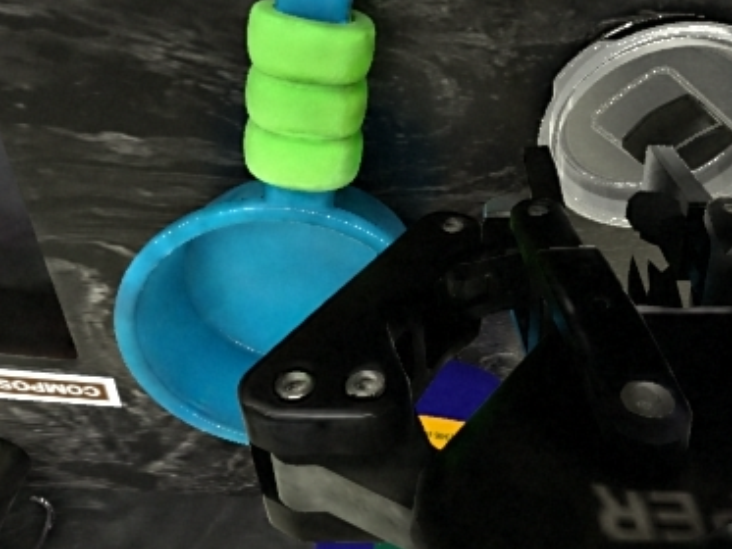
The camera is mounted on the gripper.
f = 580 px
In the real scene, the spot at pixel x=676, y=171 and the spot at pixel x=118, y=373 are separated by 333 mm, point to point.
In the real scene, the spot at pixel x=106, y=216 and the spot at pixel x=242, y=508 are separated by 316 mm, point to point.
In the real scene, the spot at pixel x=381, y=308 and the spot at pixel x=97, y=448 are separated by 414 mm, point to point.
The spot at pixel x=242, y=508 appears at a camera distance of 516 mm.
